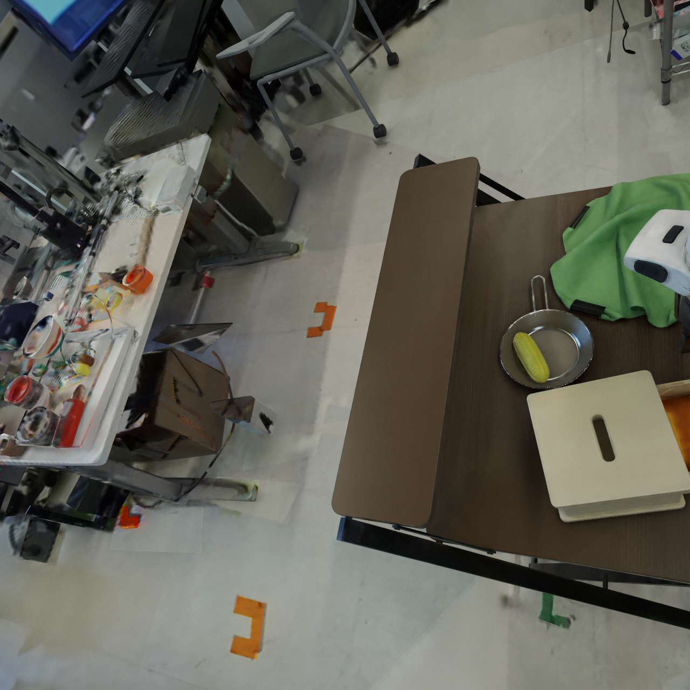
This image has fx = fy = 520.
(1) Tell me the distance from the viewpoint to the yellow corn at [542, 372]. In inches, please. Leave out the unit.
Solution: 31
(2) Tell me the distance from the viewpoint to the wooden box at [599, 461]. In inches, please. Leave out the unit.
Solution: 25
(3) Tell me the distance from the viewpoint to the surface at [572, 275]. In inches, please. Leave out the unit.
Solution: 34
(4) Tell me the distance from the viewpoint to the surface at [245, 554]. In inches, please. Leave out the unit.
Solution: 68
